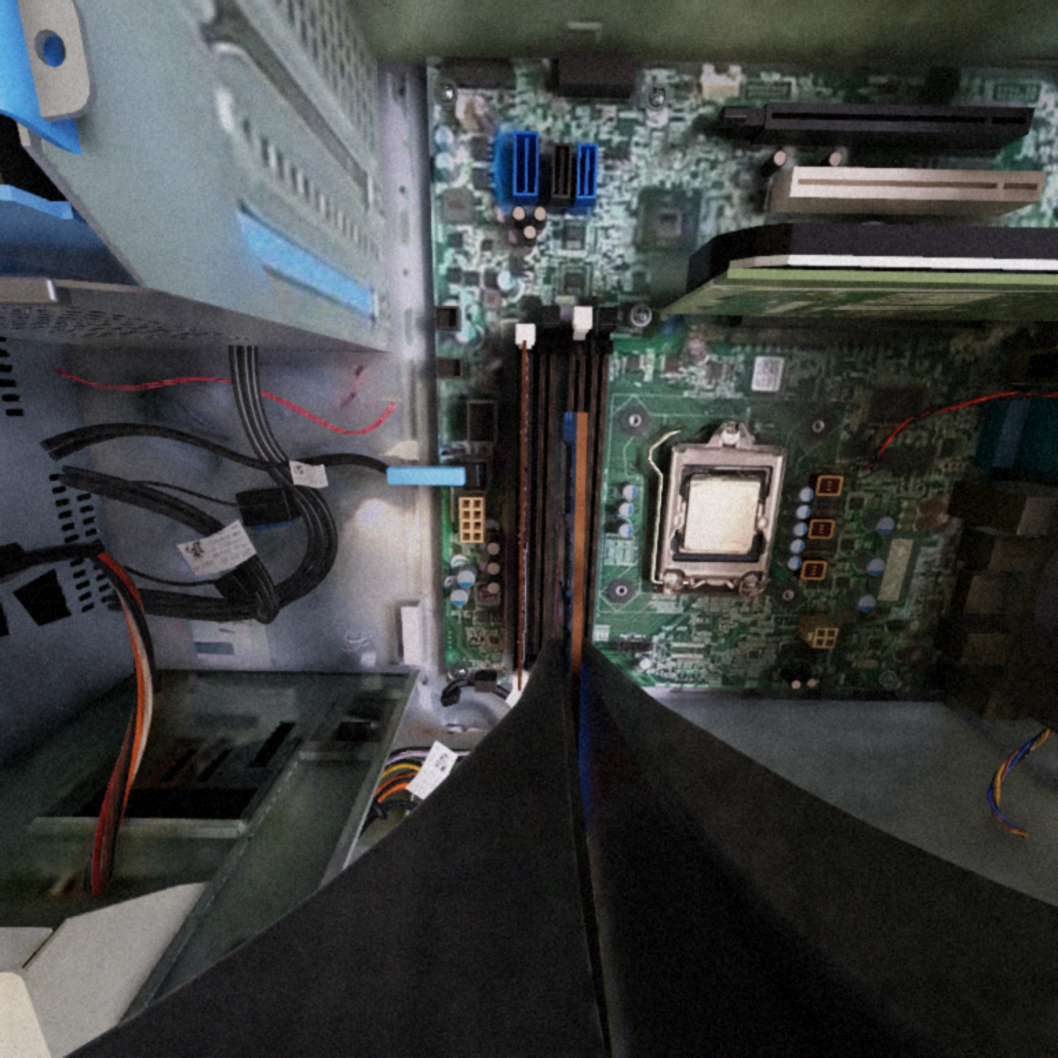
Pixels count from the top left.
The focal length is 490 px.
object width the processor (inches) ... 1.2
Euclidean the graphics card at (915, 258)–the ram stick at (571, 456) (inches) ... 4.5
